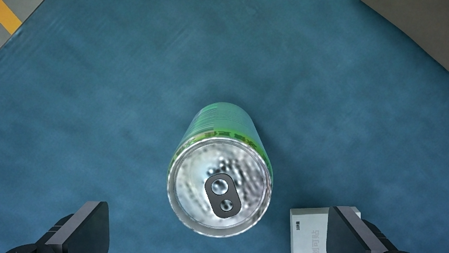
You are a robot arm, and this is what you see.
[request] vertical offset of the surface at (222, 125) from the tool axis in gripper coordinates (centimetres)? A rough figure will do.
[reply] Up 3 cm
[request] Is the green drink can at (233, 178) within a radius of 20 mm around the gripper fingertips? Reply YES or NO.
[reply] NO
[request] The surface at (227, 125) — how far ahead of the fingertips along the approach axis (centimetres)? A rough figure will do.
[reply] About 6 cm
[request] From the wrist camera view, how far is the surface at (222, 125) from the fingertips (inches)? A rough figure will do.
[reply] About 3 in
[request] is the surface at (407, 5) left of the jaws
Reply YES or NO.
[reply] NO
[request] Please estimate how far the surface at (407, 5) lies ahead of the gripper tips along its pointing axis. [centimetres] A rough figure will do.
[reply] About 12 cm
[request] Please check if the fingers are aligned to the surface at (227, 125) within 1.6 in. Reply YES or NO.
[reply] YES
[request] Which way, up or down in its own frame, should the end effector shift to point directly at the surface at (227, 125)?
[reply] Up
